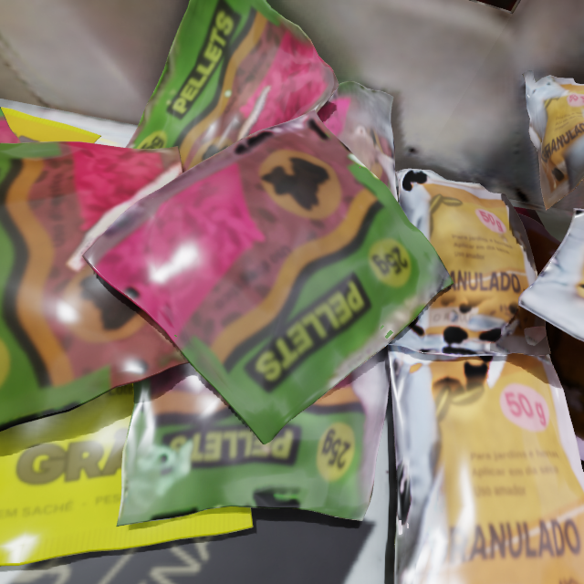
Point (166, 142) is at a depth of 13.7 centimeters.
Point (164, 422) has a depth from the camera of 10.5 centimeters.
Out of point (363, 404) and point (432, 571), the one further from the camera is point (363, 404).
From where the picture was taken, point (572, 103) is about 14.2 centimeters away.
